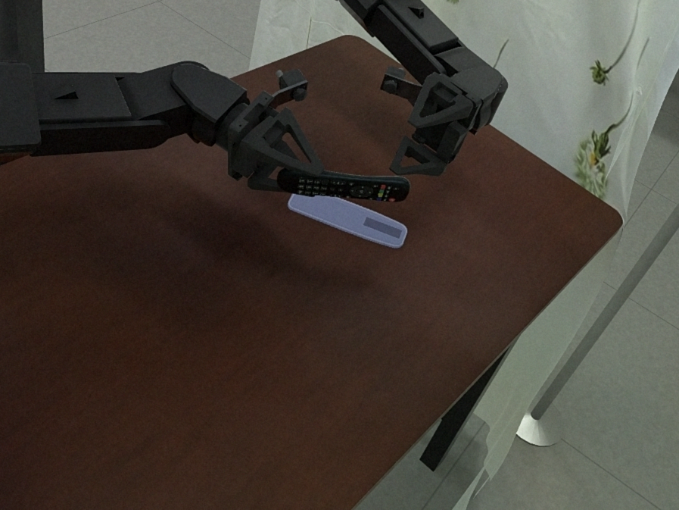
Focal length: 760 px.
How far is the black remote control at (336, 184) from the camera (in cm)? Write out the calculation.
Real size: about 14.6 cm
Endpoints: (276, 180), (409, 190)
Size in pixels = sqrt((409 - 276)^2 + (190 - 180)^2) = 133 px
Distance = focal length * real size / size in pixels = 760 * 14.6 / 133 = 83.4 cm
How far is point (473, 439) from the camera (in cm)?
171.6
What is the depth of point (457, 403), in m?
1.489
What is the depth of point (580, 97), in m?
1.197
